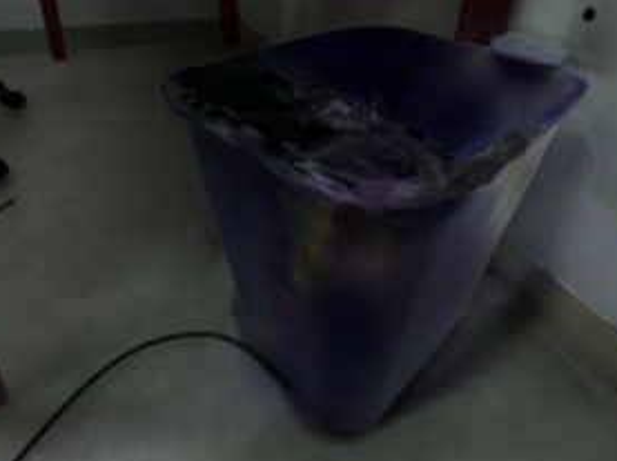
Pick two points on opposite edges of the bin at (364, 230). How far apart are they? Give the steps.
True size: about 36.4 cm
Opposite edges: (227, 266), (545, 150)
Size in the image = sqrt((545 - 227)^2 + (266 - 150)^2) = 338 px
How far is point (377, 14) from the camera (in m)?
0.883
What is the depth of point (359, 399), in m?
0.423
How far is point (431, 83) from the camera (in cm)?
57.8
